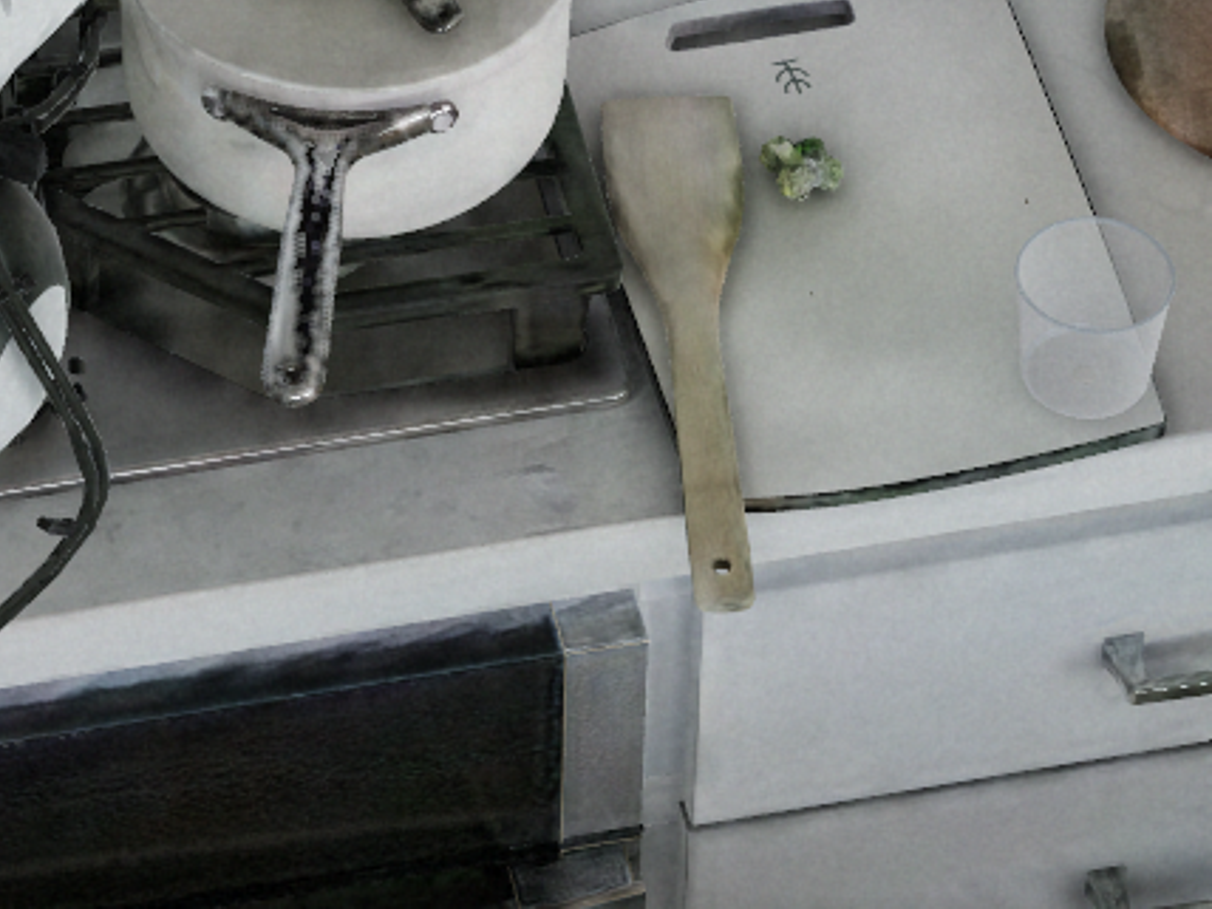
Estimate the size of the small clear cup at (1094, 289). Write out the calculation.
Actual span: about 8.8 cm
Endpoints: (1094, 215), (1094, 419)
Span in pixels = 419 - 215 = 204 px
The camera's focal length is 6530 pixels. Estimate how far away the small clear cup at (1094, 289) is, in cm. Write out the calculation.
Distance from the camera = focal length * actual span / span in pixels = 6530 * 8.8 / 204 = 281.7 cm
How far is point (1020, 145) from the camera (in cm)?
295.8
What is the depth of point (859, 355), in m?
2.87
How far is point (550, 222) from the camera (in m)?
2.88
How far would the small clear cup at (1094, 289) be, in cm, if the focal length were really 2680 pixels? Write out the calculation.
Distance from the camera = focal length * actual span / span in pixels = 2680 * 8.8 / 204 = 115.6 cm
